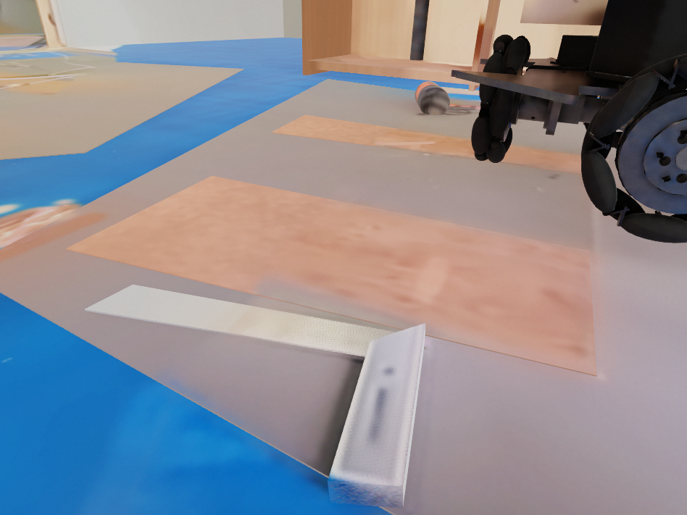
1. Distance of the surface at [411, 292] from the lens? Roughly is fine.
~38 centimeters
2. Distance of the brown plywood sheet at [525, 302] from the lens? Roughly is fine.
~38 centimeters
3. Distance of the carpenter square at [380, 407] from the lens? Roughly is fine.
~25 centimeters
4. Distance of the surface at [448, 143] from the lens? Roughly is fine.
~84 centimeters
5. Distance of the surface at [576, 59] from the lens? Roughly is fine.
~63 centimeters
6. Distance of the surface at [622, 79] from the lens? Roughly is fine.
~49 centimeters
